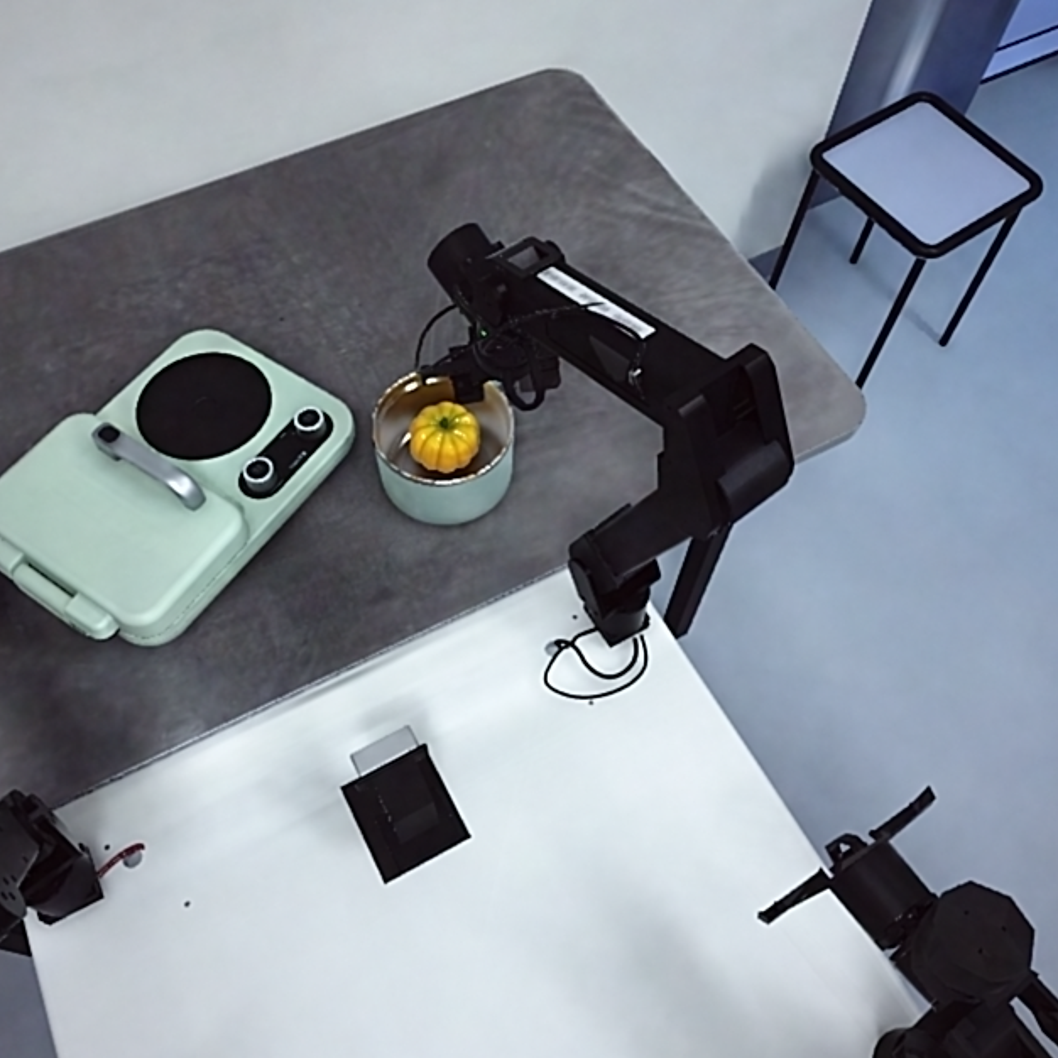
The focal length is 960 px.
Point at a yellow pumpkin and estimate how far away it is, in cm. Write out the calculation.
Position in the image: (450, 435)
Edge pixels: (417, 417), (471, 458)
Apparent span = √((471 - 417)² + (458 - 417)²) = 68 px
Actual span ≈ 7.8 cm
Distance = focal length × actual span / apparent span = 960 × 7.8 / 68 = 110.1 cm
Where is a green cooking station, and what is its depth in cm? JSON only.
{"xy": [80, 543], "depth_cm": 99.0}
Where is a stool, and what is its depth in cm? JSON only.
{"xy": [915, 186], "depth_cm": 182.1}
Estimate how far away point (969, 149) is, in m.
1.873
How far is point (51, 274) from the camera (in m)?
1.284
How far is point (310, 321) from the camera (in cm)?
125.0
